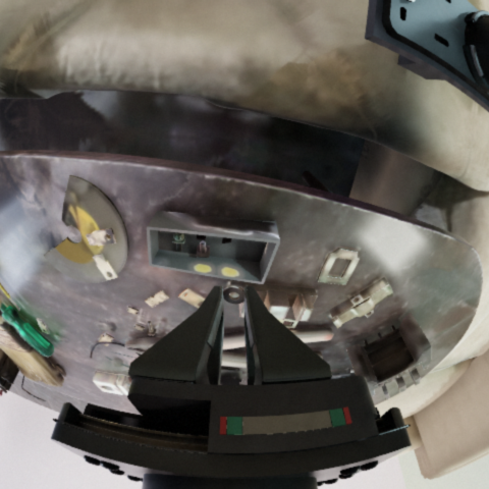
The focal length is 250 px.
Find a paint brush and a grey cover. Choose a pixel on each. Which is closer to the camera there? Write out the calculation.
Paint brush: at (14, 342), depth ~ 22.9 cm
Grey cover: at (240, 256), depth ~ 18.6 cm
Depths: 18.6 < 22.9
Closer: grey cover
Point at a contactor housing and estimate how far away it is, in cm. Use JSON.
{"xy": [398, 348], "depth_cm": 23.4}
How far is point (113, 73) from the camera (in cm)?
24.1
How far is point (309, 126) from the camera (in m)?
0.606
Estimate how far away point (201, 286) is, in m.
0.206
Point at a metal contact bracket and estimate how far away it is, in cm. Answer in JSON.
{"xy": [375, 289], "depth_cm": 20.6}
